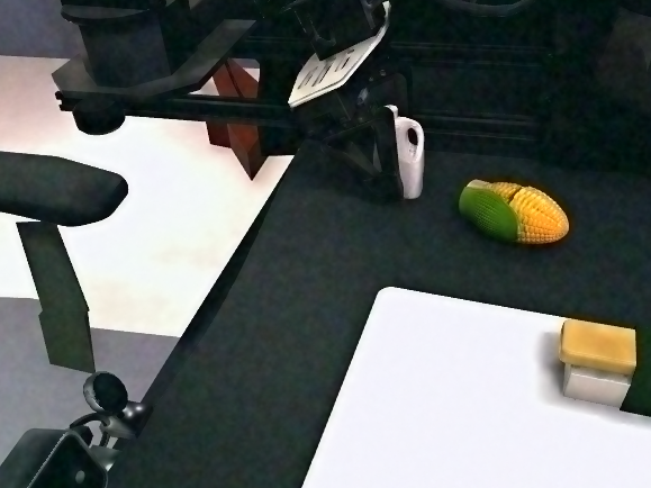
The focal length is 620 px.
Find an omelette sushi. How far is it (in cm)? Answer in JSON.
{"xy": [618, 379], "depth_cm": 32.4}
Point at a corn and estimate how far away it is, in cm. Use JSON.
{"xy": [505, 217], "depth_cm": 43.1}
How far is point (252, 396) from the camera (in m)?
0.37
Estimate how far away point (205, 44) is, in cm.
70.4
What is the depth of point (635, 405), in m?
0.33
